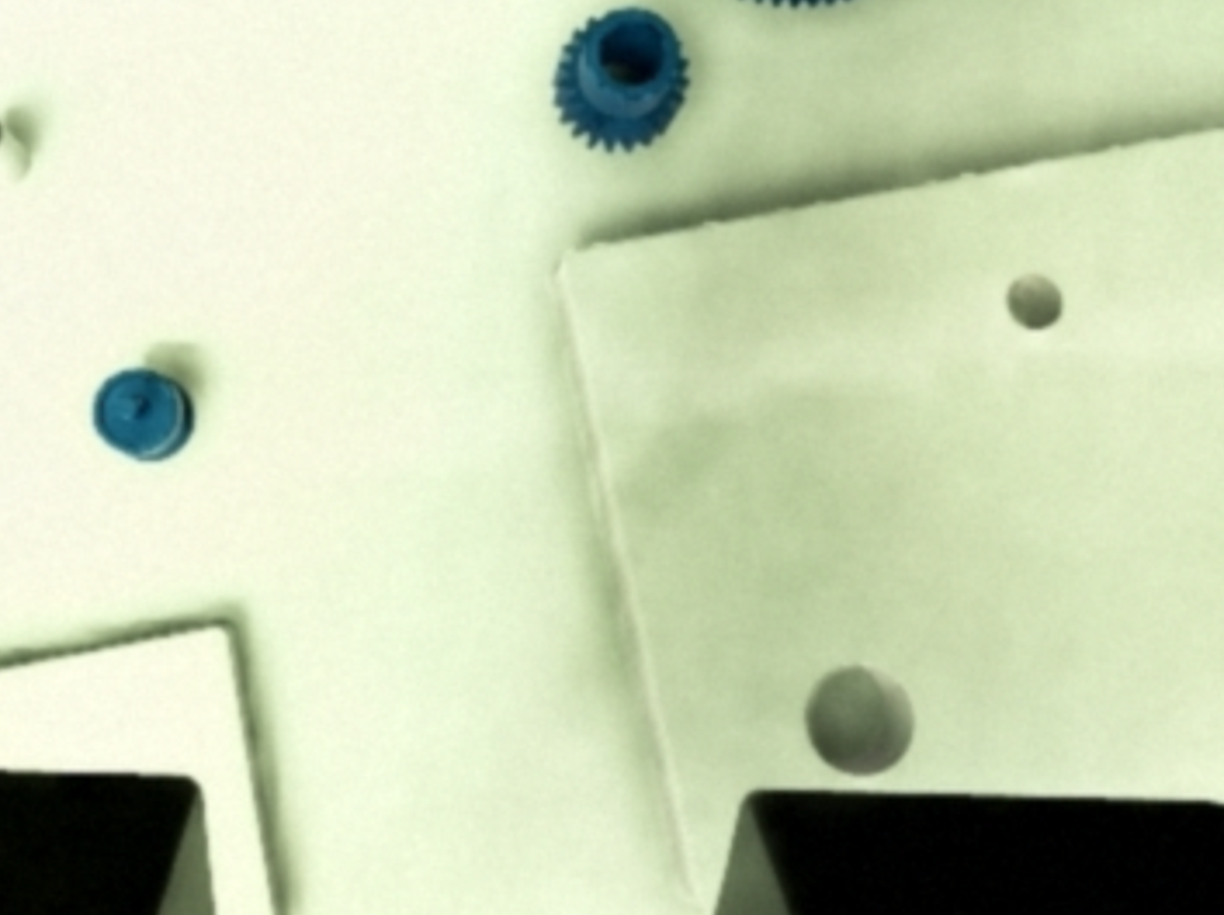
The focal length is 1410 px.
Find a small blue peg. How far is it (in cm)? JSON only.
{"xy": [164, 414], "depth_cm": 22.4}
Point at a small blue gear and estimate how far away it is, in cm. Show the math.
Location: (622, 105)
Endpoints: (554, 79), (685, 79)
Apparent span = 685 - 554 = 131 px
Real span ≈ 2.2 cm
Depth = focal length * real span / apparent span = 1410 * 2.2 / 131 = 23.7 cm
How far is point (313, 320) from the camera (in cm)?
24.1
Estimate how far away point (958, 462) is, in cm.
22.5
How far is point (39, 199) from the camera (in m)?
0.244
